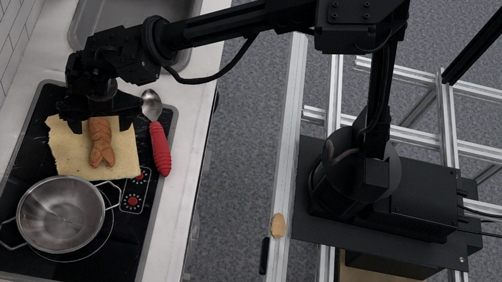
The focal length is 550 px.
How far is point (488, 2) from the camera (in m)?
2.050
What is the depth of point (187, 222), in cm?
71.9
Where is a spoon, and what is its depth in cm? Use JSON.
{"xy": [150, 97], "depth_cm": 78.7}
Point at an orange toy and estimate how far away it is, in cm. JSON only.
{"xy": [101, 142], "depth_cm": 71.7}
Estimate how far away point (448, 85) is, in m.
0.935
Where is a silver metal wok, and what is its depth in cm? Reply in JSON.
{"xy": [53, 212], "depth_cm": 68.3}
